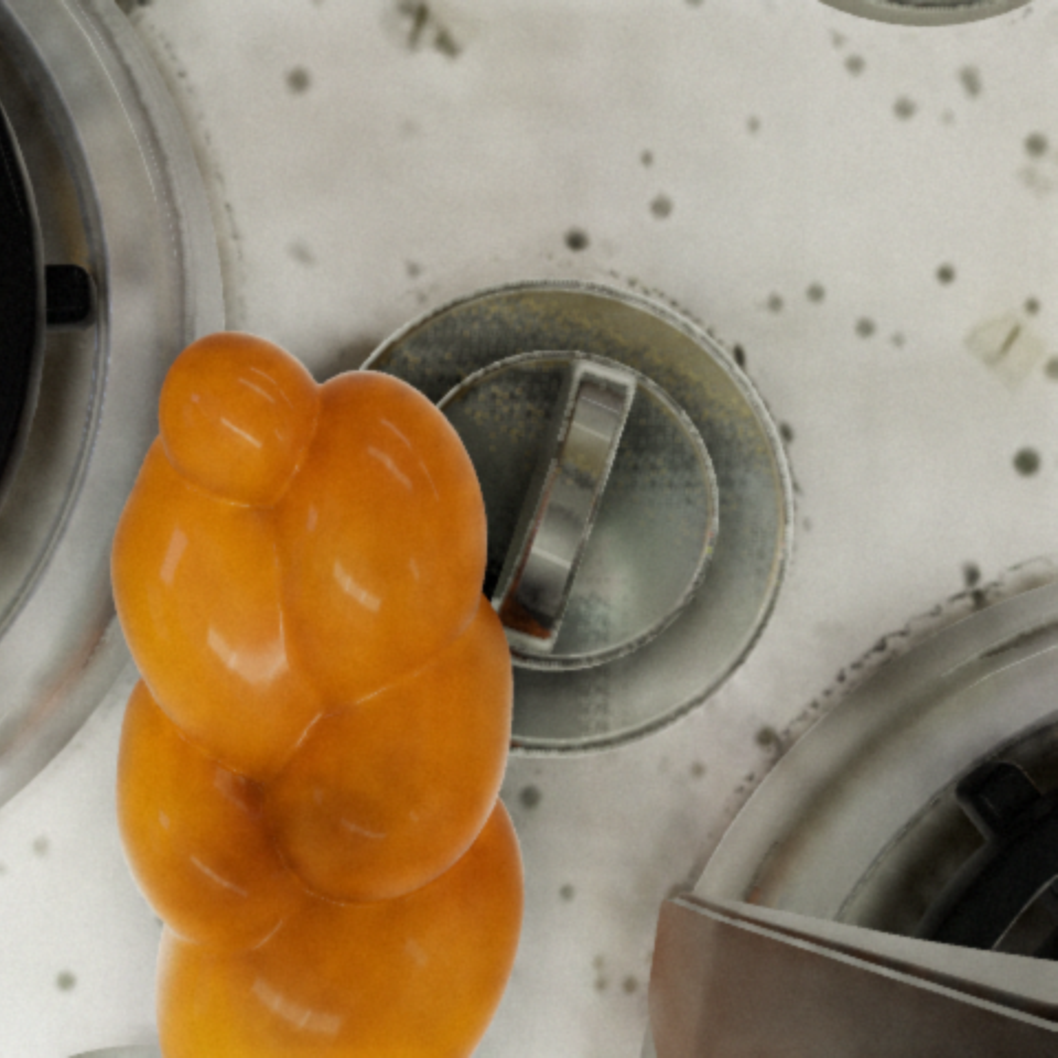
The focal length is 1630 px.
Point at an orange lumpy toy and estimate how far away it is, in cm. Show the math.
Position in the image: (263, 772)
Edges: (127, 698), (513, 691)
Size in pixels = sqrt((513 - 127)**2 + (698 - 691)**2) = 386 px
Actual size ~ 3.9 cm
Distance from the camera = focal length * actual size / size in pixels = 1630 * 3.9 / 386 = 16.5 cm
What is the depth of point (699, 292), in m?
0.18
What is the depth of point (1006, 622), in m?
0.17
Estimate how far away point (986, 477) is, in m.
0.18
